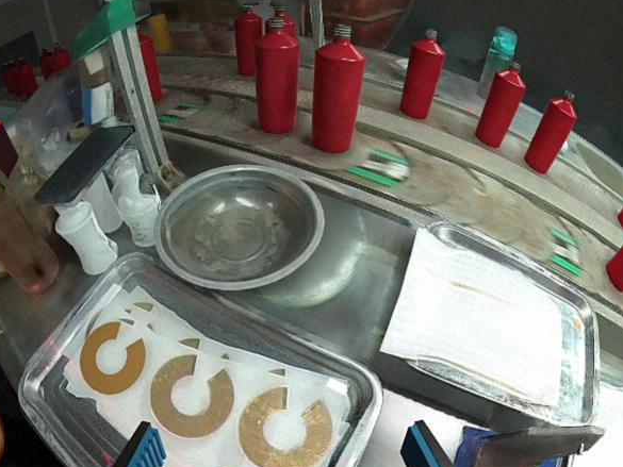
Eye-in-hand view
I'm checking: the metal bowl seen at (224, 248) further than 27 in from the camera? (Y/N) Answer: N.
Okay, the white sheet seen at (462, 315) versus the bottle seen at (332, 65): which one's closer to the camera? Answer: white sheet
The metal tray seen at (585, 368) is less than 4 in from camera, true? (Y/N) Answer: N.
Please report the distance between the lens and the spot at (315, 64). I need it in inches. Answer: 15.7
How far off is the spot at (205, 304) from whoever took this picture in inches? Answer: 11.5
What's the depth to the spot at (353, 118) in inches? Answer: 17.9
Find the real distance, not the image one, between the white sheet seen at (462, 315) and the bottle seen at (332, 65). I need it in inches. Answer: 14.3
